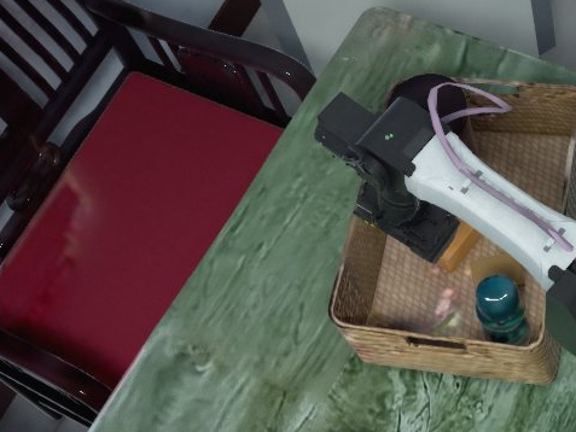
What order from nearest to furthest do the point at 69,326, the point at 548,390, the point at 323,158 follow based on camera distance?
the point at 548,390 → the point at 323,158 → the point at 69,326

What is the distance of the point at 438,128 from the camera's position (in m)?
1.184

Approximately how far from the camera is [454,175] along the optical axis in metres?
1.170

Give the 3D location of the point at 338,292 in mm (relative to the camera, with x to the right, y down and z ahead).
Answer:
(63, 95, 1536)

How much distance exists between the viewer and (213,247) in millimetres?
1754

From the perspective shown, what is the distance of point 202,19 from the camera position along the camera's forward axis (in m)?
2.736

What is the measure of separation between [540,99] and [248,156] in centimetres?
65.5

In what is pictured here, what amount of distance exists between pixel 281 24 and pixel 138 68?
28.2cm

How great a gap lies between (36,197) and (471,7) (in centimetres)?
90.0

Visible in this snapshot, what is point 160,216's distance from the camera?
2131 mm

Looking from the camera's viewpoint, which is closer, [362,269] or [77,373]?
[362,269]

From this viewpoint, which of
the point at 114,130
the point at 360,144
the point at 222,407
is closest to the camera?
the point at 360,144

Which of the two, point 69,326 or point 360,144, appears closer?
point 360,144

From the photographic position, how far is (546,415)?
1.522m

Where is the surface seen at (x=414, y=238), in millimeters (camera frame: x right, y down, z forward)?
(138, 24, 1350)

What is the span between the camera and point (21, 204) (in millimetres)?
2208

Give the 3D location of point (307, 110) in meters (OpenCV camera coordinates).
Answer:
(0.028, -0.155, 1.820)

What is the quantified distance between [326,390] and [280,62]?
58.7cm

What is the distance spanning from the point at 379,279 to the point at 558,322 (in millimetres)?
515

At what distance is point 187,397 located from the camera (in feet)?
5.441

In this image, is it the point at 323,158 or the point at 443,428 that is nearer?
the point at 443,428

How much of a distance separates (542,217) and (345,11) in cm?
122.5

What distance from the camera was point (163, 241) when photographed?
2106 millimetres
